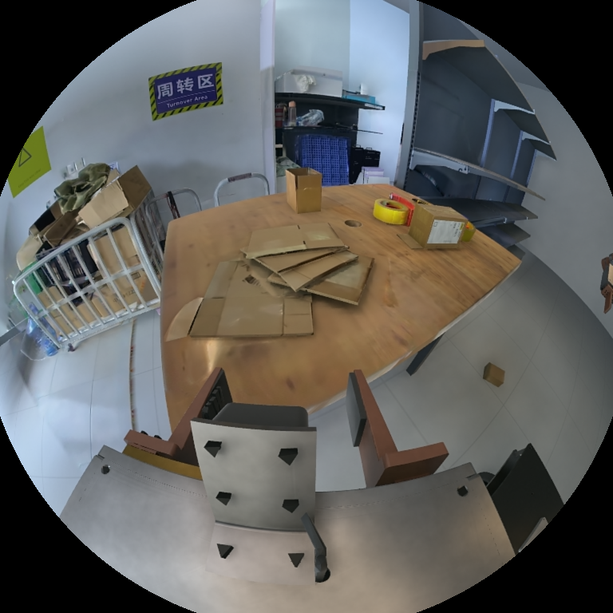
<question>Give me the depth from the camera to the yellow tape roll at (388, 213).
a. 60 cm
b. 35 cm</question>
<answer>a.</answer>
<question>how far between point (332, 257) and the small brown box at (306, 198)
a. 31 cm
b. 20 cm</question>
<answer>a.</answer>
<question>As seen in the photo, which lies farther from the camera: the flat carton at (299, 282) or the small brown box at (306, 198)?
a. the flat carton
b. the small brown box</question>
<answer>b.</answer>
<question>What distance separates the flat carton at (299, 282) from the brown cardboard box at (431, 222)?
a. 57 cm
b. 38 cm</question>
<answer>b.</answer>
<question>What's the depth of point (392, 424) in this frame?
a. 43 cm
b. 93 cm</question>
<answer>b.</answer>
